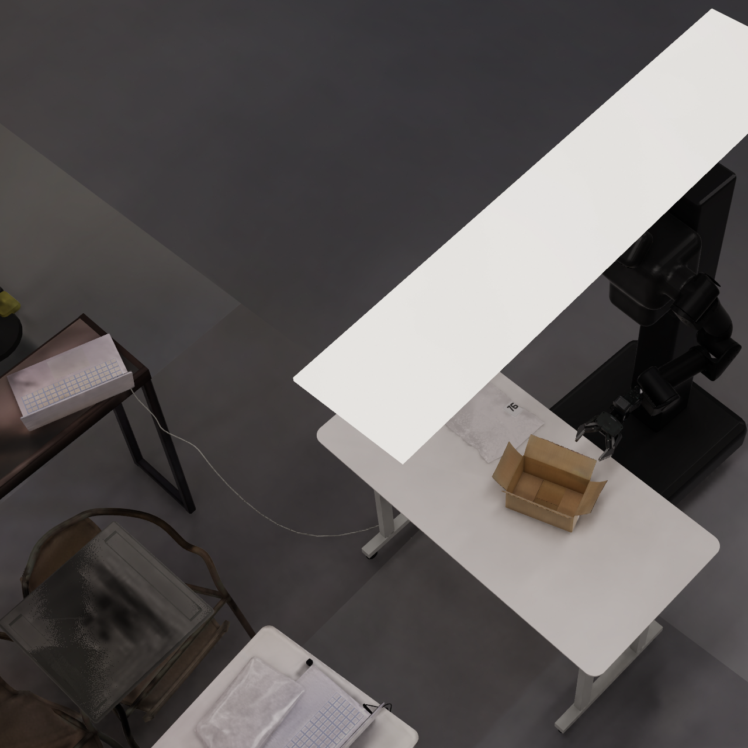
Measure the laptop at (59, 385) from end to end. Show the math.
True size ≈ 35.9 cm
Opposite edges: (18, 403), (122, 359)
Apparent size = √((122 − 18)² + (403 − 359)²) = 113 px
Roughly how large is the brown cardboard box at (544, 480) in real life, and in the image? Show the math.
True size ≈ 31.5 cm
Opposite edges: (499, 462), (595, 502)
Apparent size = √((595 − 499)² + (502 − 462)²) = 104 px
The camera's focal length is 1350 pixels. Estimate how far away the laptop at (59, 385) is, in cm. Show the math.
Depth = focal length × true size ÷ apparent size = 1350 × 35.9 ÷ 113 = 428.9 cm
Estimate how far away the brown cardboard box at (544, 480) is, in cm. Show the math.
Depth = focal length × true size ÷ apparent size = 1350 × 31.5 ÷ 104 = 408.9 cm
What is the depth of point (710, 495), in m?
5.07
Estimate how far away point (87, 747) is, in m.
4.22
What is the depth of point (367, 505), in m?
5.14
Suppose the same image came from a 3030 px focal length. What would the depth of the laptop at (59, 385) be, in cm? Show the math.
Depth = focal length × true size ÷ apparent size = 3030 × 35.9 ÷ 113 = 962.6 cm
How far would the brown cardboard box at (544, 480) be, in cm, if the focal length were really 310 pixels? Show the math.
Depth = focal length × true size ÷ apparent size = 310 × 31.5 ÷ 104 = 93.9 cm
